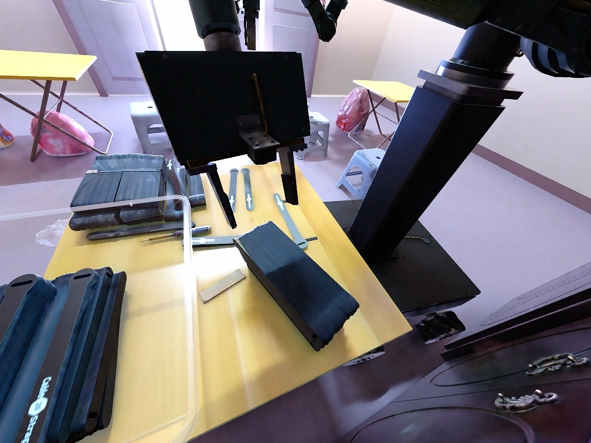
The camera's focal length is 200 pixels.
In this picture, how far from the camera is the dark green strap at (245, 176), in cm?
Depth: 62.6cm.
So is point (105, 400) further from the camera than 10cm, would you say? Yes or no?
yes
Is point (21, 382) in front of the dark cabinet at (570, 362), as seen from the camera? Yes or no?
yes
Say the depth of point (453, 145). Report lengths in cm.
46.4cm.
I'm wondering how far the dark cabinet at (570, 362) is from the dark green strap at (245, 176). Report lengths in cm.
Somewhere around 74.4cm.
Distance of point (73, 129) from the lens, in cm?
Close to 136.0cm.
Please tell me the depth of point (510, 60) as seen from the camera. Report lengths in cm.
Approximately 37.5cm.
